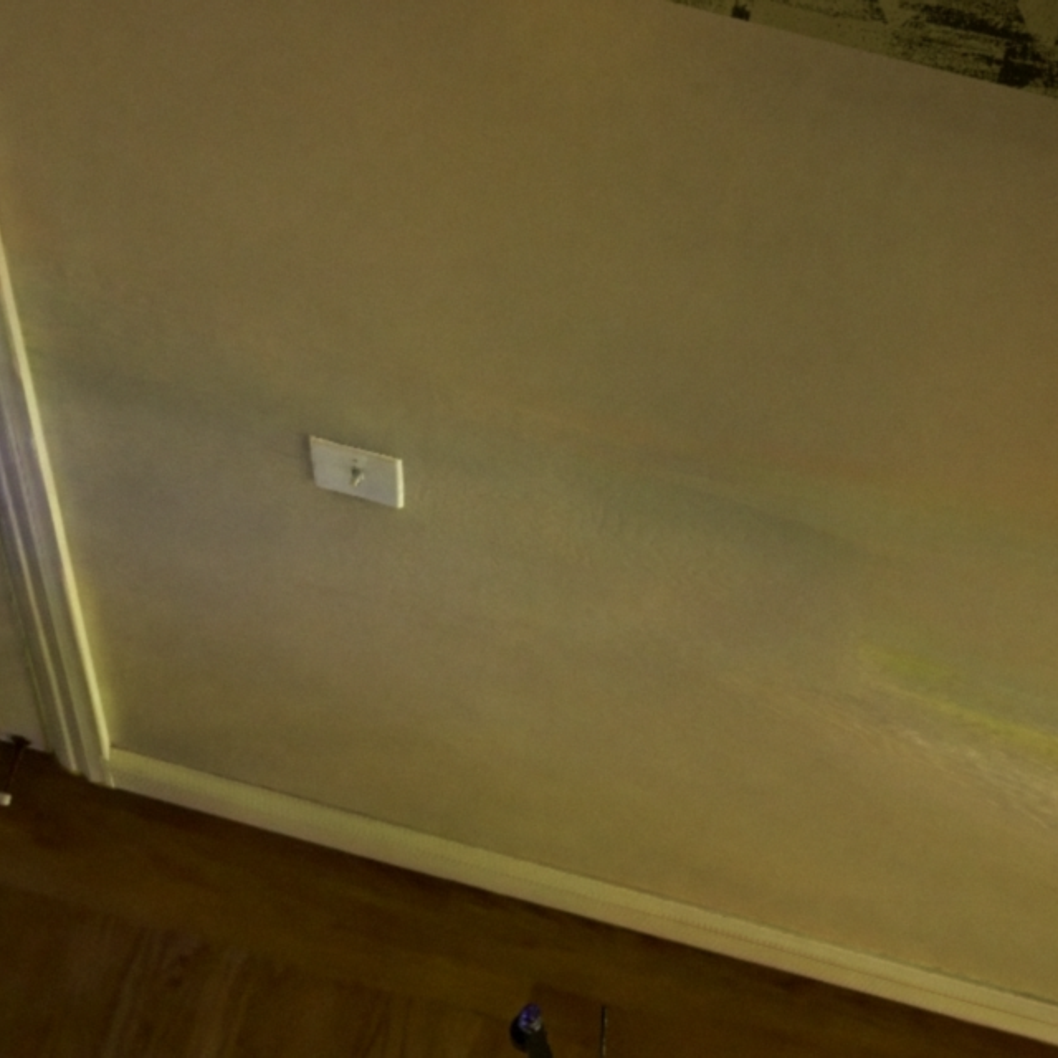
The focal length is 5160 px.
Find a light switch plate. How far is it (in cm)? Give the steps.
Position in the image: (384, 468)
Edge pixels: (312, 460), (403, 484)
Size in the image = √((403 - 312)² + (484 - 460)²) = 94 px
Real size ≈ 8.1 cm
Distance = focal length × real size / size in the image = 5160 × 8.1 / 94 = 444.6 cm
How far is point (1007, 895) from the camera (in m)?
5.156
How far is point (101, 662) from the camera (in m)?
5.279
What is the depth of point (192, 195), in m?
3.930
